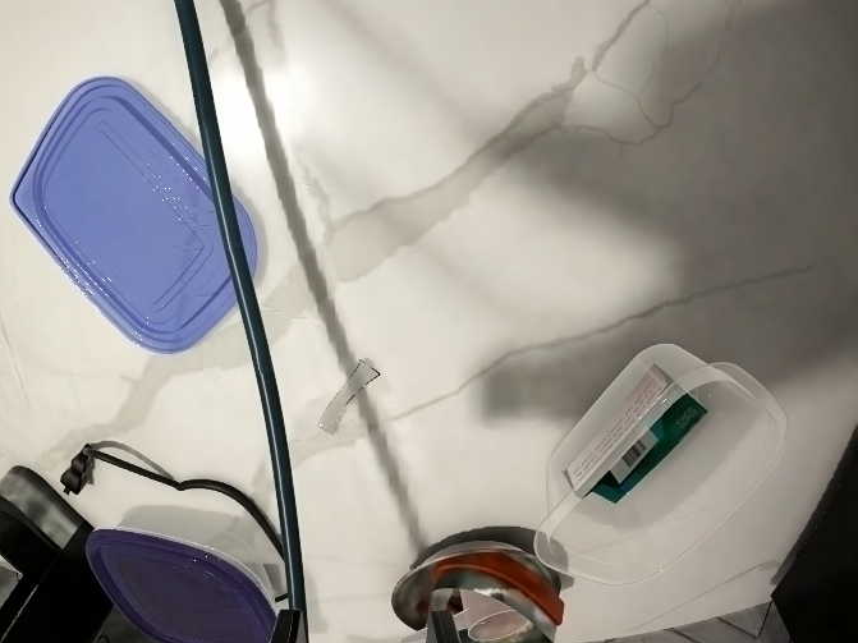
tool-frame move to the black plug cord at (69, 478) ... Left 24.7 centimetres / down 5.1 centimetres / forward 20.7 centimetres.
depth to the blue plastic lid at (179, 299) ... 25.7 centimetres.
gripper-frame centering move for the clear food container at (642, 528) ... Right 18.7 centimetres / down 5.7 centimetres.
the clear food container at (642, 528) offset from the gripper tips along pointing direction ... 14.3 centimetres.
